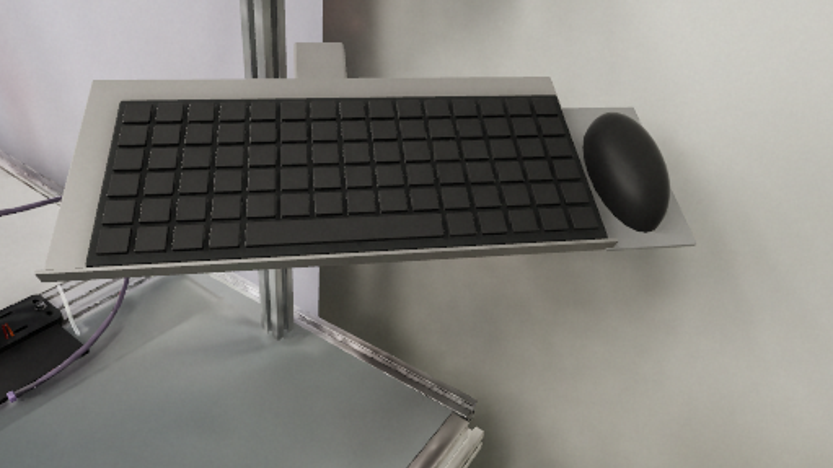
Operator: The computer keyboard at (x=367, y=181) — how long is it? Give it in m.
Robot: about 0.35m
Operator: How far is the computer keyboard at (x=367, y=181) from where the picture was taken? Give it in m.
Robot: about 0.41m
